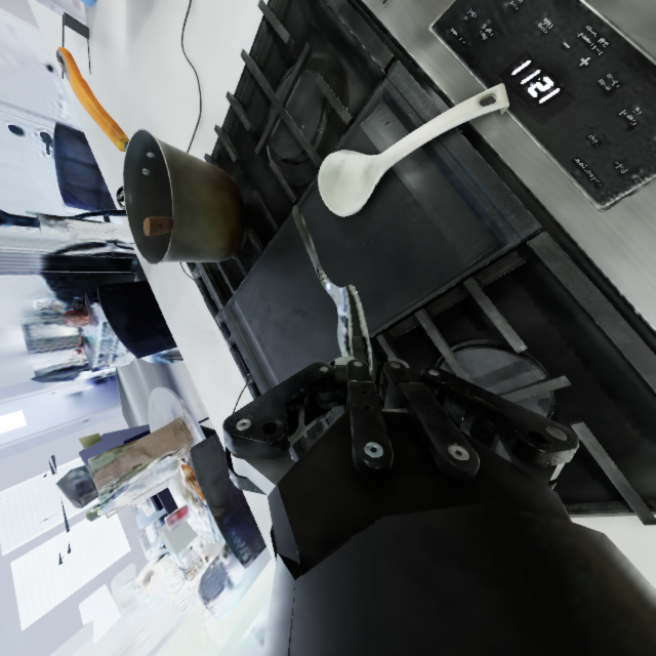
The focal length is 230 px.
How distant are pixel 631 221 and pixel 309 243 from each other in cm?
27.2

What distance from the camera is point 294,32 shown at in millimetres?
355

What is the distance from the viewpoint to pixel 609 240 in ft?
0.641

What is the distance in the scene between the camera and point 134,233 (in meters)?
0.421

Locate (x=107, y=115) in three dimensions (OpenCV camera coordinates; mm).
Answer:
(-343, -330, 357)

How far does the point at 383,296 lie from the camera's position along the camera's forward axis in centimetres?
30.1

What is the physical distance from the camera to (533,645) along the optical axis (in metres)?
0.025

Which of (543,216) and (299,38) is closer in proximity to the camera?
(543,216)

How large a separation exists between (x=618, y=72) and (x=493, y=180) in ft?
0.371

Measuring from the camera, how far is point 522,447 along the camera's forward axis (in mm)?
80

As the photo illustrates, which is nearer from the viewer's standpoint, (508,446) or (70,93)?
(508,446)

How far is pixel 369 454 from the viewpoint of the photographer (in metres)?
0.068

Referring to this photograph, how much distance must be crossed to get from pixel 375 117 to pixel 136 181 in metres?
0.416

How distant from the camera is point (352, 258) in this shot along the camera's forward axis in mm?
319

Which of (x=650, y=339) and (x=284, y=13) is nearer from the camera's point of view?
(x=650, y=339)

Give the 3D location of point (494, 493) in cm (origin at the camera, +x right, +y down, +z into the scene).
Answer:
(4.7, 4.7, 6.5)
